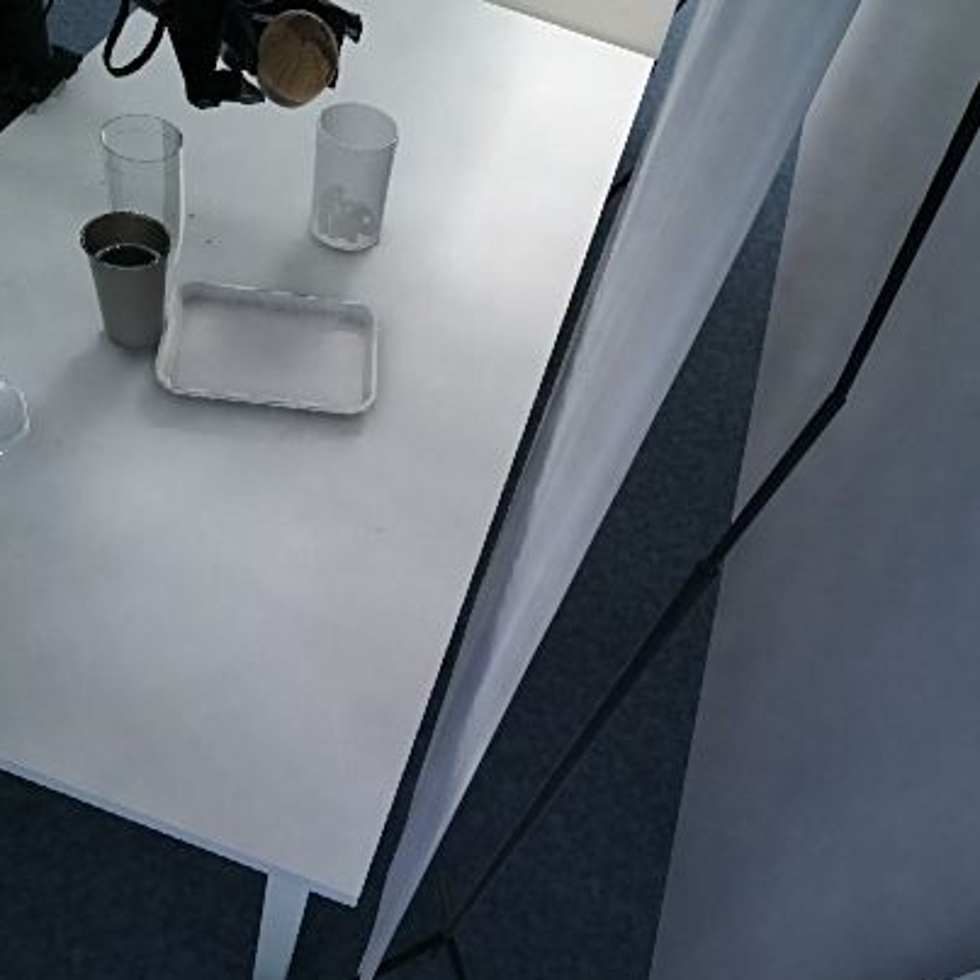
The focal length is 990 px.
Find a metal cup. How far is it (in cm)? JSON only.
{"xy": [122, 280], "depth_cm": 99.9}
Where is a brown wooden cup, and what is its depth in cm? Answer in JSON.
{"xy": [295, 35], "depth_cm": 93.5}
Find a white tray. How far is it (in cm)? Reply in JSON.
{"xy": [341, 351], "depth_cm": 114.0}
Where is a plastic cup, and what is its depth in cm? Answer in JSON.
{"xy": [346, 169], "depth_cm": 115.5}
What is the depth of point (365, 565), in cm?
97.9
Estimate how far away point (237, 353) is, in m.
1.110
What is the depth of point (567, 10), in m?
1.723
